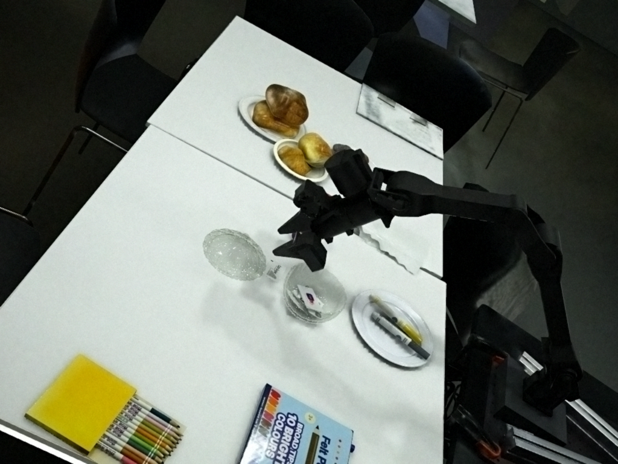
From where this photo was taken, how far away is the brown pastries located at 279,105? Answer in a sentence. The distance from the camera to the brown pastries located at 279,105 is 1.63 m.
From where this photo was taken, how far away is the glass container located at 301,273? Answer in a sentence. From the viewpoint of this photo, the glass container located at 301,273 is 1.30 m away.
How much more distant than the yellow pencil pack located at 76,391 is the golden bread located at 317,147? Answer in a sentence. Taking the yellow pencil pack located at 76,391 as the reference, the golden bread located at 317,147 is farther away by 0.65 m.
Am I right that the clear glass dish located at 218,244 is closer to the camera than point 297,165, or not? Answer yes or no. Yes.
